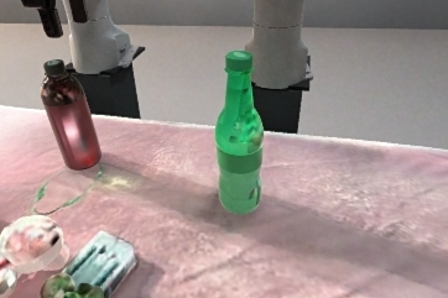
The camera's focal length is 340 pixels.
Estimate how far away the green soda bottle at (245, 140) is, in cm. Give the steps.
True span ≈ 5.9 cm
Endpoints: (215, 140), (263, 140)
Span in the image = 263 - 215 = 48 px
Depth = focal length * true span / span in the image = 340 * 5.9 / 48 = 41.8 cm
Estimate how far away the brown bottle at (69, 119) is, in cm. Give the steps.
True span ≈ 6.3 cm
Endpoints: (50, 126), (90, 113)
Span in the image = sqrt((90 - 50)^2 + (126 - 113)^2) = 42 px
Depth = focal length * true span / span in the image = 340 * 6.3 / 42 = 51.0 cm
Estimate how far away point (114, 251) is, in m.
0.423
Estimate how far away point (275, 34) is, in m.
0.749
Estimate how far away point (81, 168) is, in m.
0.578
